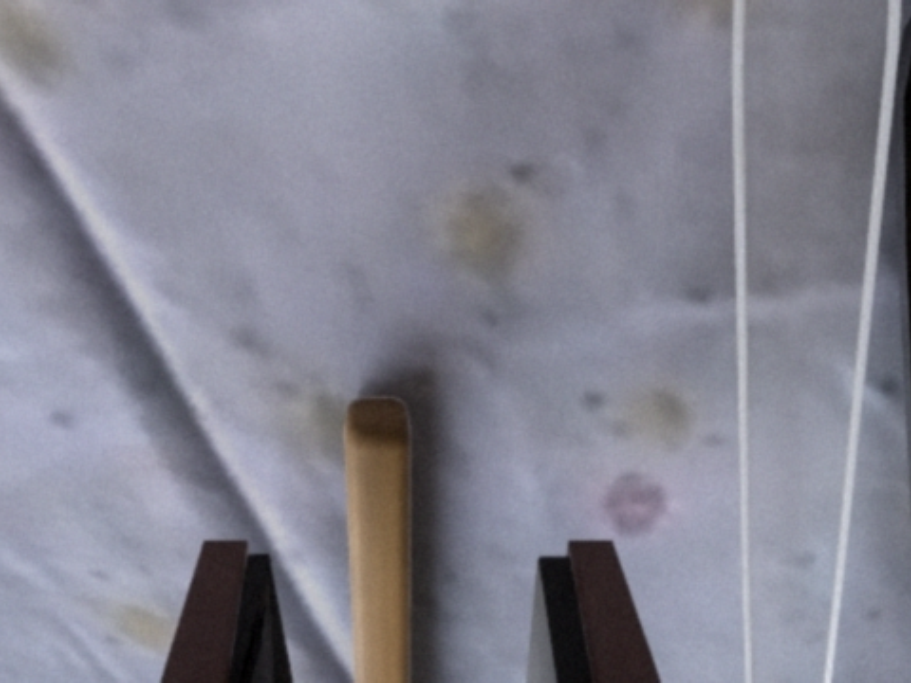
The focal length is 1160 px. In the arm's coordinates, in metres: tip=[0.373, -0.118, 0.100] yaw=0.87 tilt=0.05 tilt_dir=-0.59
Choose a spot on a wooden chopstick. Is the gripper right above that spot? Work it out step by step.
Wooden chopstick: pixel (386, 443)
Spot straight below the gripper: (405, 535)
Gap right in the picture ≈ -0.002 m
Gap up in the picture ≈ 0.014 m
Picture right, in the arm's axes = (cos(yaw), sin(yaw)) = (cos(0.87), sin(0.87)) = (0.645, 0.764)
Picture up, in the arm's axes = (-sin(yaw), cos(yaw)) = (-0.764, 0.645)
Move = gap right × picture right + gap up × picture up = -0.002 × (0.645, 0.764) + 0.014 × (-0.764, 0.645) = (-0.012, 0.008) m
Goal = tip + move = (0.373, -0.118) + (-0.012, 0.008) = (0.361, -0.110) m
Length of the move = √((-0.012)² + 0.008²) = 0.014 m
Lined up (within 0.02 m)? 0.014 < 0.02, so yes
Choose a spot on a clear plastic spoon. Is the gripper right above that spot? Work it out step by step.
Clear plastic spoon: pixel (809, 59)
Spot straight below the gripper: (405, 535)
Gap right in the picture ≈ 0.034 m
Gap up in the picture ≈ 0.055 m
Picture right, in the arm's axes = (cos(yaw), sin(yaw)) = (cos(0.87), sin(0.87)) = (0.645, 0.764)
Picture up, in the arm's axes = (-sin(yaw), cos(yaw)) = (-0.764, 0.645)
Move = gap right × picture right + gap up × picture up = 0.034 × (0.645, 0.764) + 0.055 × (-0.764, 0.645) = (-0.020, 0.061) m
Goal = tip + move = (0.373, -0.118) + (-0.020, 0.061) = (0.353, -0.057) m
Length of the move = √((-0.020)² + 0.061²) = 0.064 m
Lined up (within 0.02 m)? 0.064 ≥ 0.02, so no
